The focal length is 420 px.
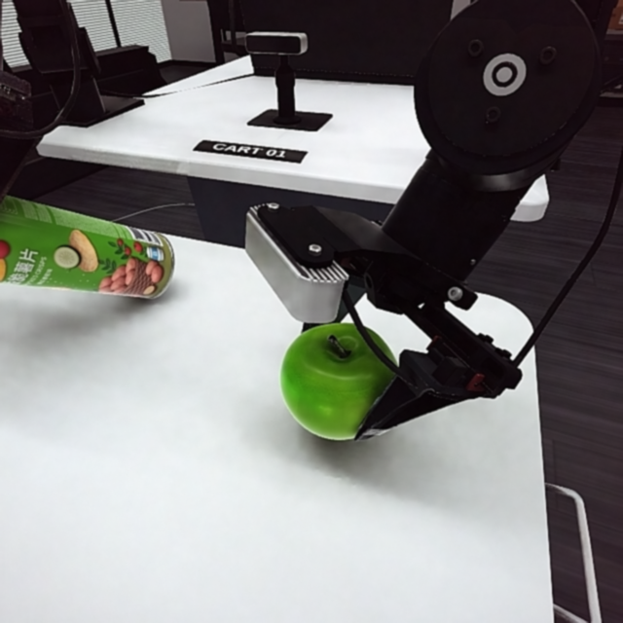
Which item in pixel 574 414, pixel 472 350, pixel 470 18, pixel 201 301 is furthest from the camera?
pixel 574 414

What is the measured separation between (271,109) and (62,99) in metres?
0.300

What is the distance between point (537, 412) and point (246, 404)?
22.7 centimetres

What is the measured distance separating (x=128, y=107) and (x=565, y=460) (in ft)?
3.903

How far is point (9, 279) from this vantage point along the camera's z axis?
0.314m

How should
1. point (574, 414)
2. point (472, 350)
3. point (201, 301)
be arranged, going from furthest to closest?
1. point (574, 414)
2. point (201, 301)
3. point (472, 350)

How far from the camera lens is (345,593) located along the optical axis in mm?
233

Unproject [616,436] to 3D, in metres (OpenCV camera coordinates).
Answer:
(0.774, 0.317, 1.067)

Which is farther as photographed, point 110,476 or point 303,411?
point 110,476

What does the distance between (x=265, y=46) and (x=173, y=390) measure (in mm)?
446

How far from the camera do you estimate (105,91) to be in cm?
67.6

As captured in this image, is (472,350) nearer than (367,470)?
Yes

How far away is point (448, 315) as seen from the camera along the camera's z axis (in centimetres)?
22.9

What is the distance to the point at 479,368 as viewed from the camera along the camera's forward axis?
8.13 inches

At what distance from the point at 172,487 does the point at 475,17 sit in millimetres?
298

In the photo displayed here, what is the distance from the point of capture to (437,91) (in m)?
0.154

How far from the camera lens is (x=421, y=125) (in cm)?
16.0

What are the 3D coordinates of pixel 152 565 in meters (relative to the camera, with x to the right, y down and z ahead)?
(-0.093, 0.148, 0.245)

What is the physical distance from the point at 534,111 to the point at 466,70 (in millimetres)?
28

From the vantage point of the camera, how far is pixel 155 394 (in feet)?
1.122

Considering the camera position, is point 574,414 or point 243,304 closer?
point 243,304

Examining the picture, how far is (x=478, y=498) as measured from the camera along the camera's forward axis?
27.3 centimetres

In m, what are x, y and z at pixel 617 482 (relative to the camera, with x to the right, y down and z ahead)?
(0.709, 0.395, 0.973)
